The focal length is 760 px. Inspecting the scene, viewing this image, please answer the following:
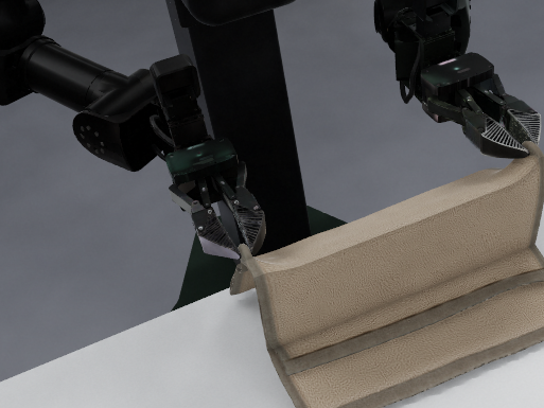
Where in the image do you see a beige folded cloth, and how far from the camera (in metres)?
(470, 299), 0.847 metres

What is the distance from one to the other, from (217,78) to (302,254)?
58.4cm

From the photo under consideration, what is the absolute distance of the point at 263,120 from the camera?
1372 millimetres

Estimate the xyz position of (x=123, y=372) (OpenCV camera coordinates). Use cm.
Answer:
(-17.4, 19.7, 88.4)

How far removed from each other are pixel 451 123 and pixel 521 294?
5.889 feet

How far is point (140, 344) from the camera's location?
3.002 feet

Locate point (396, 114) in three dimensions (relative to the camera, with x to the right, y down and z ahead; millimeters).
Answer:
(432, -311, 2676)

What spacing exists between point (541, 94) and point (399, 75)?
1776 mm

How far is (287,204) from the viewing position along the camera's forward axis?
4.908 ft

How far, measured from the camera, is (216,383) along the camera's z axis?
851 mm

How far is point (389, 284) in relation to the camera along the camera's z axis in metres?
0.83

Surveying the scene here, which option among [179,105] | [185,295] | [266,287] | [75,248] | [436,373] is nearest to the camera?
[266,287]

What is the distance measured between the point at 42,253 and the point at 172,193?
5.349 ft

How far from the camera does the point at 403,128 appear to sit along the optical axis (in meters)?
2.60

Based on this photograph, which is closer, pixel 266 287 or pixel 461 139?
pixel 266 287

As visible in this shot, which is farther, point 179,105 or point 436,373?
point 179,105

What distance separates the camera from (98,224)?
2440mm

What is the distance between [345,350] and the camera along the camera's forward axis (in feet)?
2.67
